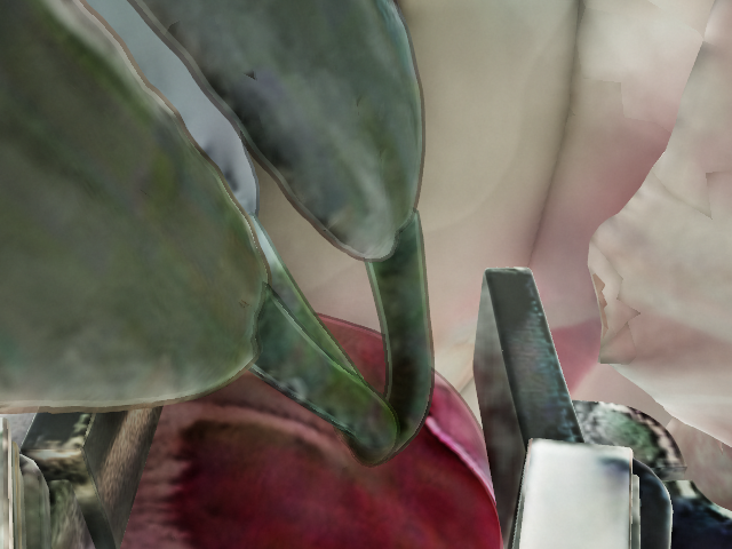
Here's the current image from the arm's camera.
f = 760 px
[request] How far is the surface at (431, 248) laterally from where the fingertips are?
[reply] right: 2.3 cm
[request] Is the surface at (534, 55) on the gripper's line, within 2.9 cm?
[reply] no
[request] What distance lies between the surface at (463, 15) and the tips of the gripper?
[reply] 6.7 cm
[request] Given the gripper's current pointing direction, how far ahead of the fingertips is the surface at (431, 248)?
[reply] 5.3 cm
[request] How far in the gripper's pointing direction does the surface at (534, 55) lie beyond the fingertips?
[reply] 6.5 cm
